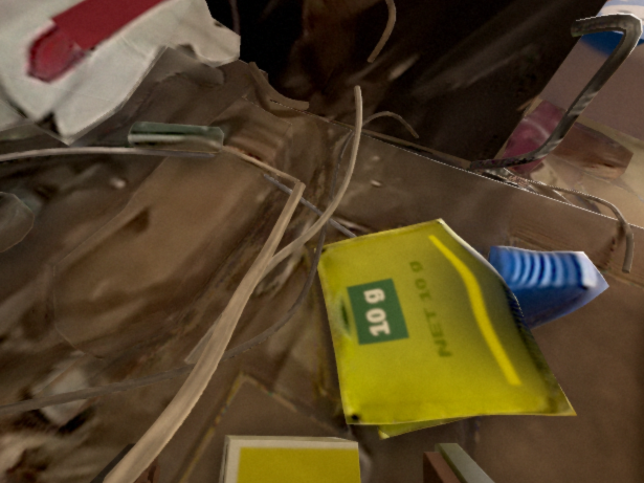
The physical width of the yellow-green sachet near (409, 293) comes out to 5.2 cm.
